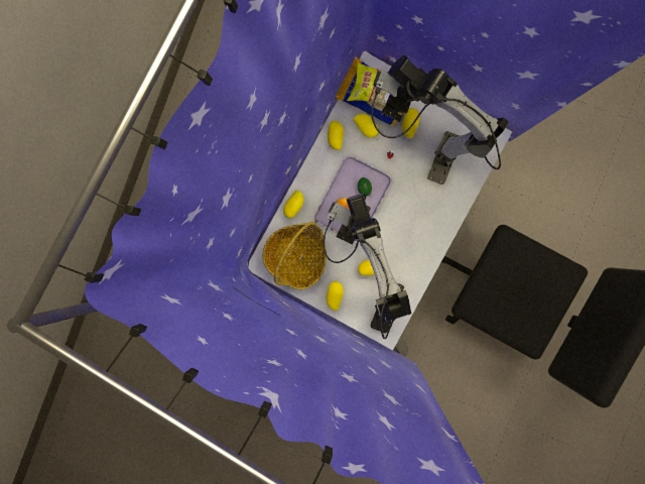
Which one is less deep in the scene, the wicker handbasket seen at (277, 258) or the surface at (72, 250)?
Closer: the wicker handbasket seen at (277, 258)

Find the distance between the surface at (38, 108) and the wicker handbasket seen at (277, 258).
About 1.09 meters.

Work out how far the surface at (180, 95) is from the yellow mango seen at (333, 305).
Roughly 1.65 meters in a straight line.

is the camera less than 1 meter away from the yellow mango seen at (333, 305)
No

